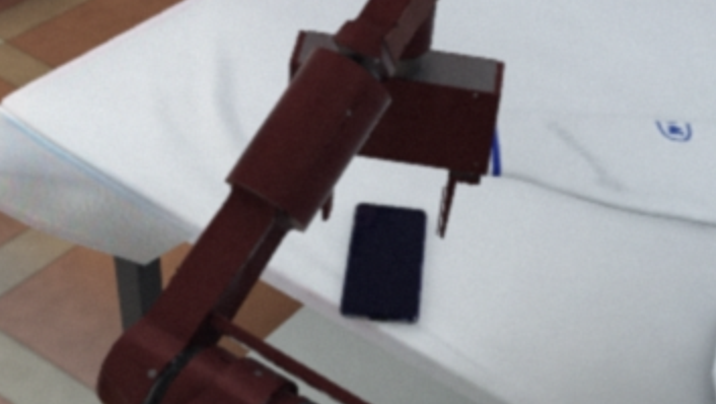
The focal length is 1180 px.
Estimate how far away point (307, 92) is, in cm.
73.4
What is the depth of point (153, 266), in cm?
144.0
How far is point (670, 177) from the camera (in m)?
1.29
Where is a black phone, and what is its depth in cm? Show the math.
Position in the image: (394, 297)
Opposite edges: (346, 259), (423, 268)
Size in pixels = √((423 - 346)² + (268 - 259)²) = 78 px
Actual size ≈ 7.4 cm
Depth = focal length · actual size / size in pixels = 1180 · 7.4 / 78 = 111.9 cm
